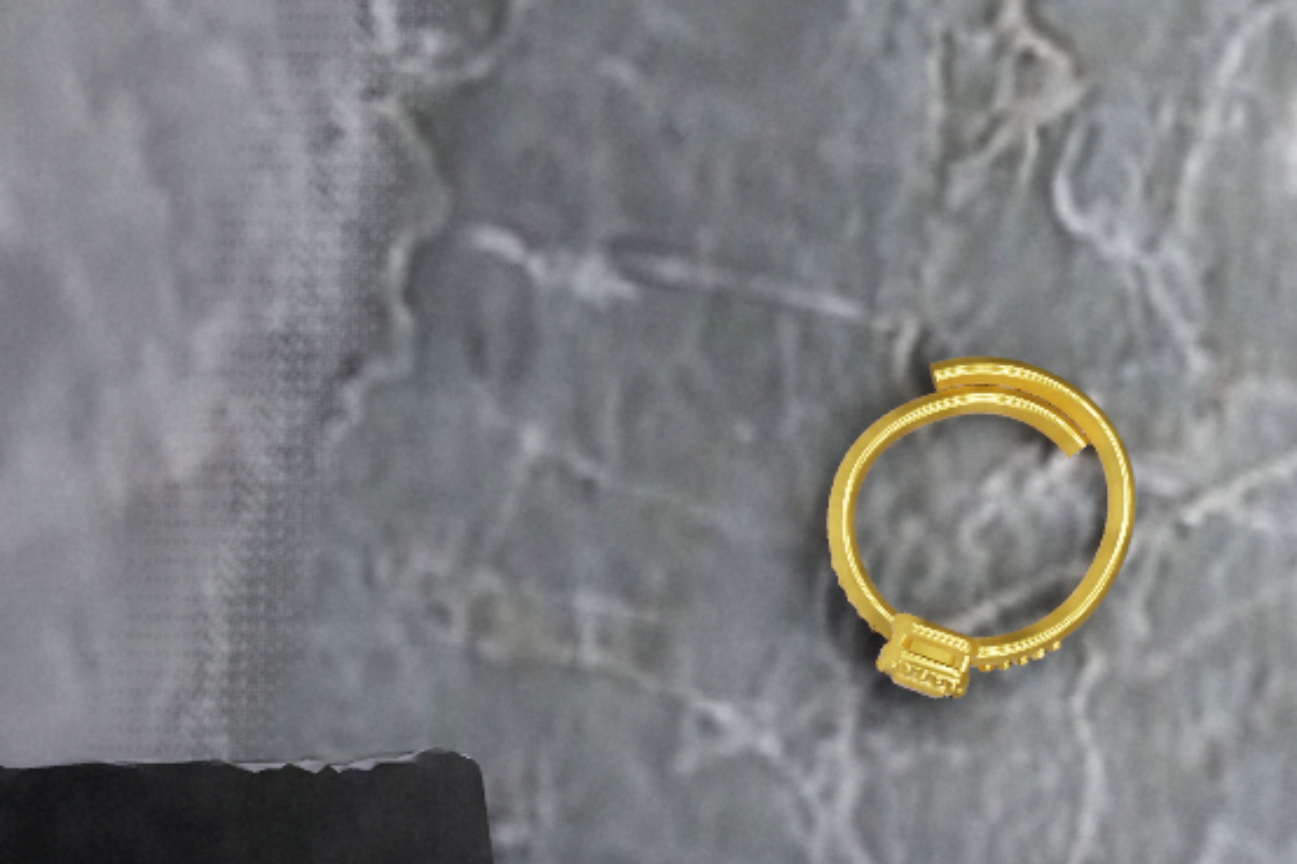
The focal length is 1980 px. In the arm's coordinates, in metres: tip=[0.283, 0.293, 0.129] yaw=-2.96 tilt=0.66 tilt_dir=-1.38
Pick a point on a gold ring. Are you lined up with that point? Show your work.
Gold ring: at (921, 652)
Spot straight below the gripper: (904, 662)
Offset right in the picture ≈ 0.000 m
Offset up in the picture ≈ 0.001 m
Picture right, in the arm's axes = (cos(yaw), sin(yaw)) = (cos(-2.96), sin(-2.96)) = (-0.984, -0.181)
Picture up, in the arm's axes = (-sin(yaw), cos(yaw)) = (0.181, -0.984)
Move = offset right × picture right + offset up × picture up = 0.000 × (-0.984, -0.181) + 0.001 × (0.181, -0.984) = (0.000, -0.001) m
Target = tip + move = (0.283, 0.293) + (0.000, -0.001) = (0.283, 0.292) m
Length of the move = √(0.000² + (-0.001)²) = 0.001 m
Lined up (within 0.02 m)? 0.001 < 0.02, so yes
